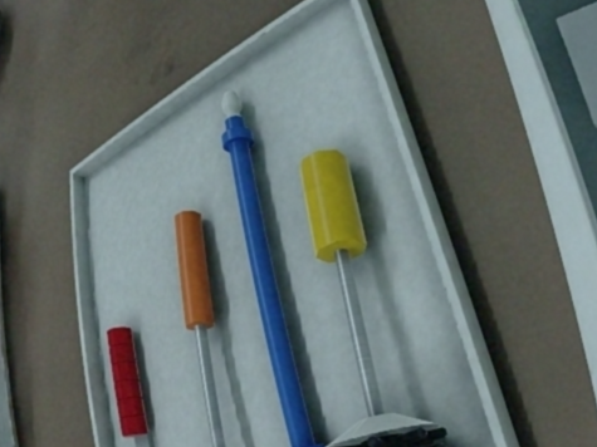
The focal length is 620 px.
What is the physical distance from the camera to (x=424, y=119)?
0.260 metres

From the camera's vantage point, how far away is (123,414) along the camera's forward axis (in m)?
0.314

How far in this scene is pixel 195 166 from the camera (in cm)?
33.7

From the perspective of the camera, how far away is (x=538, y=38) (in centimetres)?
101.3

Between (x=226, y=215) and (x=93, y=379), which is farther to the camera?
(x=93, y=379)

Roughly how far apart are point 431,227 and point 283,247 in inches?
3.17

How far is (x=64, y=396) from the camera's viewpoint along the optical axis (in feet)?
1.256

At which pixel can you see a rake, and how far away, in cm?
(192,293), 29.6 cm

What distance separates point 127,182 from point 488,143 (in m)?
0.227

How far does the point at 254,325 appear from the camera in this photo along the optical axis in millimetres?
289

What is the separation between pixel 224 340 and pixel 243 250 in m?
0.045

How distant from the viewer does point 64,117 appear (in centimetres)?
45.3

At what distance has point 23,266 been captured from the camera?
0.447 m

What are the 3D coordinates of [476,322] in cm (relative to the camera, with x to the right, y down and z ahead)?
(6.6, 3.8, 22.5)

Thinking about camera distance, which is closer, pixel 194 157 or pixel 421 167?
pixel 421 167

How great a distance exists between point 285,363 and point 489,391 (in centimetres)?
9.0

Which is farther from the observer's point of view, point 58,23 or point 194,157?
point 58,23

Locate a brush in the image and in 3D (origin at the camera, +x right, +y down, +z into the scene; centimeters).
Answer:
[370, 442], at (2.2, 7.2, 19.3)

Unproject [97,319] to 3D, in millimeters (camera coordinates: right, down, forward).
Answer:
(-124, 60, 366)
